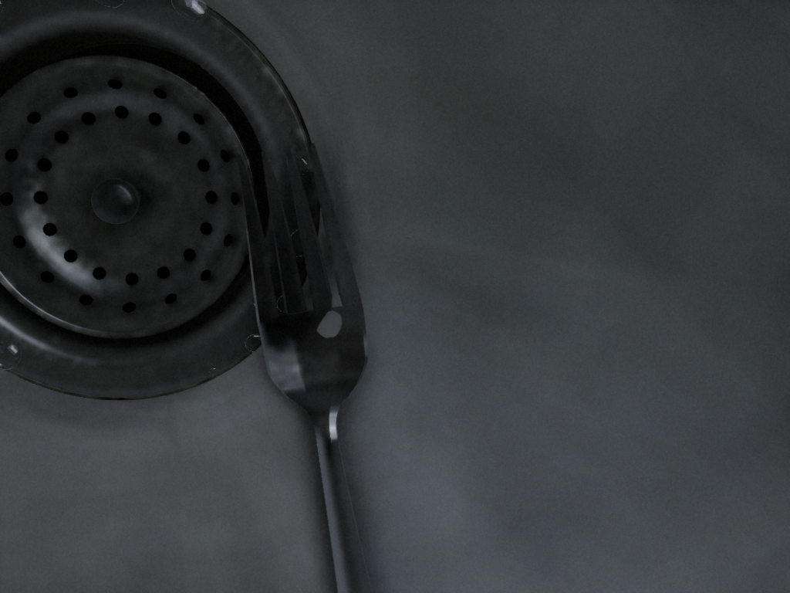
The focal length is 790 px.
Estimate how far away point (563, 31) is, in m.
0.19
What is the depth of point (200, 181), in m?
0.24
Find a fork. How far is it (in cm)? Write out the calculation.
Location: (320, 358)
Edge pixels: (270, 378), (367, 364)
Apparent span = √((367 − 270)² + (378 − 364)²) = 98 px
Actual span ≈ 2.7 cm
Depth = focal length × actual span ÷ apparent span = 790 × 2.7 ÷ 98 = 21.8 cm
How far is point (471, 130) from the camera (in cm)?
20.1
